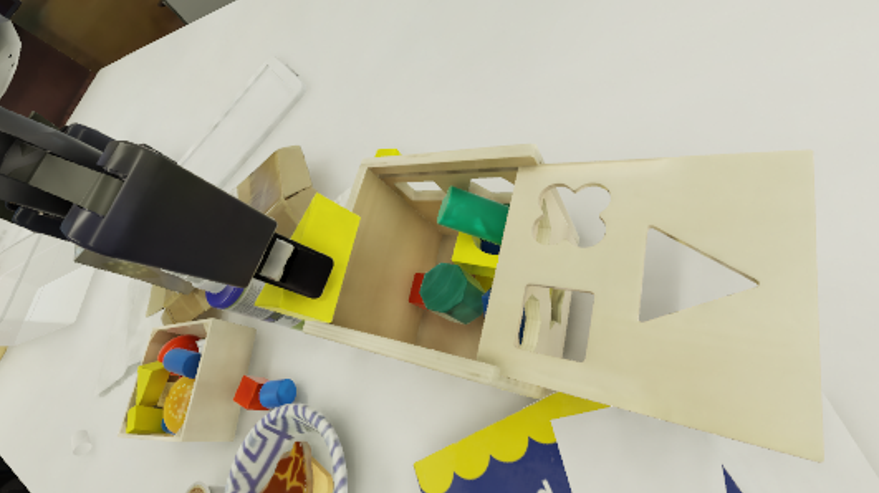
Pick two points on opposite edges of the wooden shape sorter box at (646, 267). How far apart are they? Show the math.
True span ≈ 26.2 cm
Edges: (347, 200), (817, 306)
Span in pixels = √((817 − 347)² + (306 − 200)²) = 482 px
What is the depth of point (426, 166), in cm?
27.1
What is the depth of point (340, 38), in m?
0.700
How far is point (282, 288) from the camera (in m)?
0.180
